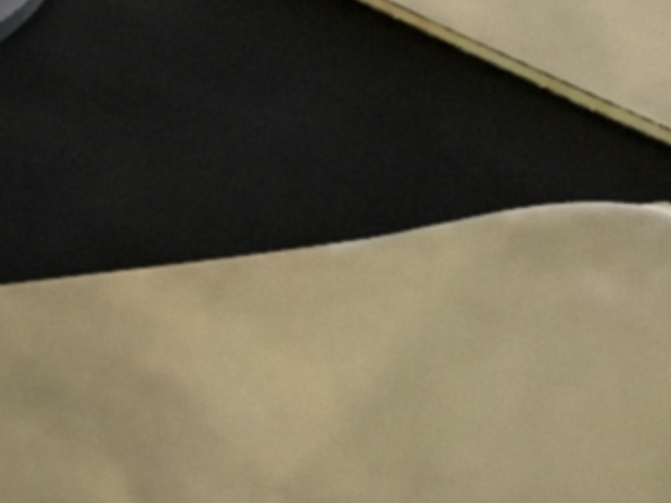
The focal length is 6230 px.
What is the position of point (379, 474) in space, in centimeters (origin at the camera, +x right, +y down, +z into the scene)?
(0.4, 2.1, 57.7)

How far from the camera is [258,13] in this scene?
0.64 metres

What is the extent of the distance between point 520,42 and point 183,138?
0.04m

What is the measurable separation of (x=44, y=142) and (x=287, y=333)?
4.2cm

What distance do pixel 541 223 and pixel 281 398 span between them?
0.104 ft

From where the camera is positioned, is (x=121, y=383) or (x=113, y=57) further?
(x=113, y=57)

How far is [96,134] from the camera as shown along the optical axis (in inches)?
24.49

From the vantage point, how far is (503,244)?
59.4 cm

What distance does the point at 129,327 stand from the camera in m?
0.59

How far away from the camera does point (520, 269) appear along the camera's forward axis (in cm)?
59.0

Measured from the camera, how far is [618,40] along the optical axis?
64.2 centimetres

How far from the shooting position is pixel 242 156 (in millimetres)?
622

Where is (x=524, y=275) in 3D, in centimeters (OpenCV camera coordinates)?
(1.8, 0.2, 59.0)

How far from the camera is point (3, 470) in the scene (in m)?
0.57

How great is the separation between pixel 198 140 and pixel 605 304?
0.06 meters

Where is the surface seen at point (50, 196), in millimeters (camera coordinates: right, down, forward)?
(-28, -5, 613)

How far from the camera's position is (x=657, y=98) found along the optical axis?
634 mm

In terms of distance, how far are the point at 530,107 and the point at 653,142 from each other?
0.01 meters

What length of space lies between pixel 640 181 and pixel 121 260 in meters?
0.06
